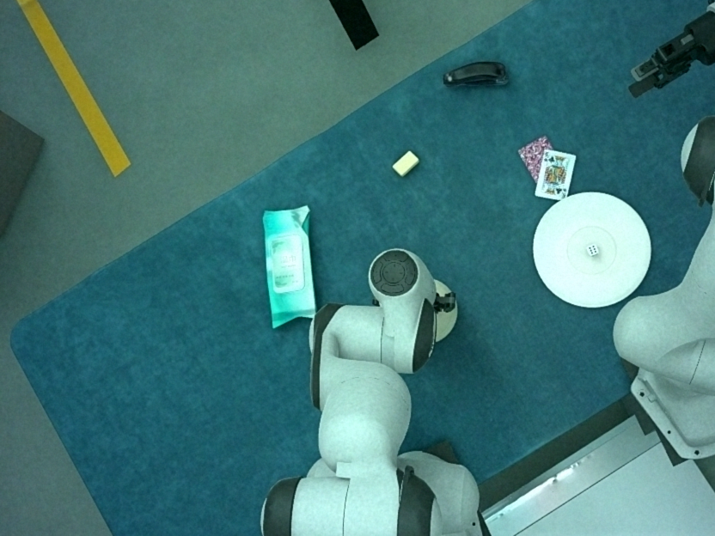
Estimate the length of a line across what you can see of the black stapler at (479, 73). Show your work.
Real span ≈ 11.5 cm
Edges: (443, 75), (506, 72)
Span in pixels = √((506 − 443)² + (75 − 72)²) = 63 px
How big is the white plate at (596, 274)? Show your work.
Real span ≈ 20.2 cm
Edges: (533, 249), (650, 249)
Span in pixels = 650 − 533 = 117 px
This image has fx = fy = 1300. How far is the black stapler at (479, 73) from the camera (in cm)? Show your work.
Depth = focal length × real span ÷ span in pixels = 1300 × 11.5 ÷ 63 = 237.3 cm
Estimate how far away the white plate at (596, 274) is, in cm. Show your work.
Depth = focal length × real span ÷ span in pixels = 1300 × 20.2 ÷ 117 = 224.4 cm
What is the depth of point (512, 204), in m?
2.310
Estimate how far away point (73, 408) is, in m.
2.327
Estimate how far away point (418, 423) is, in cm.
226.1
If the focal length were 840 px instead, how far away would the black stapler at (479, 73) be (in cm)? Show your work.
Depth = focal length × real span ÷ span in pixels = 840 × 11.5 ÷ 63 = 153.3 cm
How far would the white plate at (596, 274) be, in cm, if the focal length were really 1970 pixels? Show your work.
Depth = focal length × real span ÷ span in pixels = 1970 × 20.2 ÷ 117 = 340.1 cm
